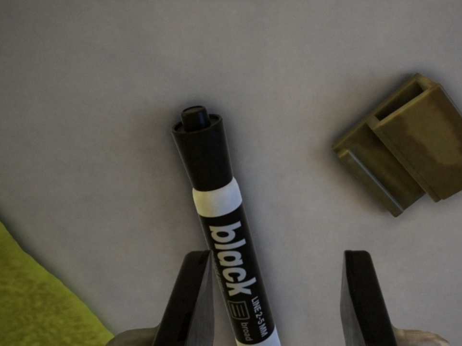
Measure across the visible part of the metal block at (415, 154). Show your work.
Real span ≈ 4.5 cm
Edges: (378, 105), (448, 197)
Span in the image = sqrt((448 - 378)^2 + (197 - 105)^2) = 116 px
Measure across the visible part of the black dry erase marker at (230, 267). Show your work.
Real span ≈ 1.7 cm
Edges: (215, 272), (258, 260)
Span in the image = sqrt((258 - 215)^2 + (272 - 260)^2) = 45 px
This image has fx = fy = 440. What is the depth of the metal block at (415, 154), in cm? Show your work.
Depth = focal length * real span / span in the image = 440 * 4.5 / 116 = 17.1 cm
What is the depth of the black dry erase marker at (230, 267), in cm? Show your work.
Depth = focal length * real span / span in the image = 440 * 1.7 / 45 = 16.6 cm
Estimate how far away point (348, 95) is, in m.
0.16
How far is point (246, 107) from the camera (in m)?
0.16
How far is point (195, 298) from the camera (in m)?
0.10
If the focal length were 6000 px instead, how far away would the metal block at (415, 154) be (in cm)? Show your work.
Depth = focal length * real span / span in the image = 6000 * 4.5 / 116 = 232.8 cm
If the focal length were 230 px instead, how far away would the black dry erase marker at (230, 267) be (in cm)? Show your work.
Depth = focal length * real span / span in the image = 230 * 1.7 / 45 = 8.7 cm
